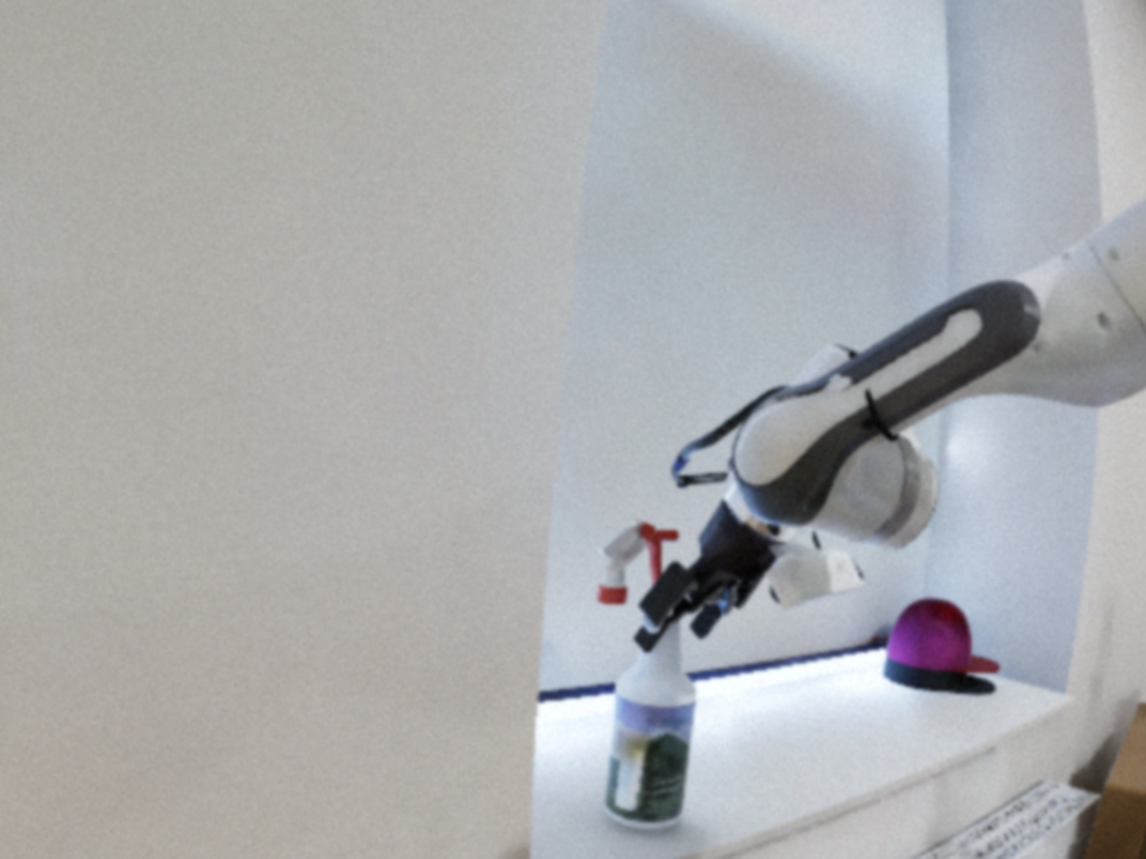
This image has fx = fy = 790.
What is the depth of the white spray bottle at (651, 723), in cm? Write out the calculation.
Actual span ≈ 8.3 cm
Opposite edges: (613, 720), (693, 727)
Span in pixels = √((693 − 613)² + (727 − 720)²) = 80 px
Depth = focal length × actual span / span in pixels = 790 × 8.3 / 80 = 82.0 cm
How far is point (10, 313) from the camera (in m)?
0.36
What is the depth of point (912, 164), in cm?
151.9
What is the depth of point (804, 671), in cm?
147.0
